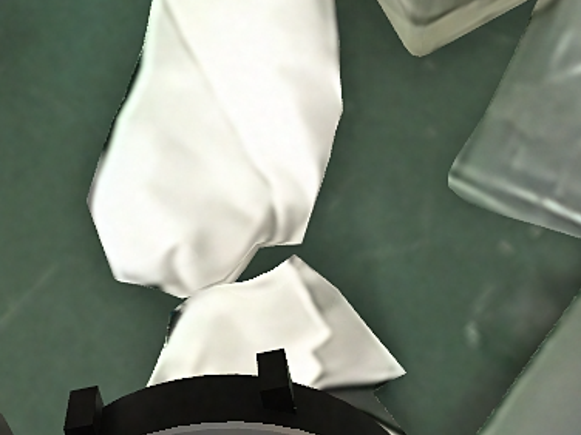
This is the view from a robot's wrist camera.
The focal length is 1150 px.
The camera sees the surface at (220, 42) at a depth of 13 inches.
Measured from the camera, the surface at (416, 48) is 13 inches away.
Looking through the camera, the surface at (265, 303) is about 12 inches away.
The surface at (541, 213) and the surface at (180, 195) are 4 inches apart.
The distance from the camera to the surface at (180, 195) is 13 inches.
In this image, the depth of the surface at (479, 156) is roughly 13 inches.
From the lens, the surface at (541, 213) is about 13 inches away.
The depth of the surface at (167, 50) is 13 inches.
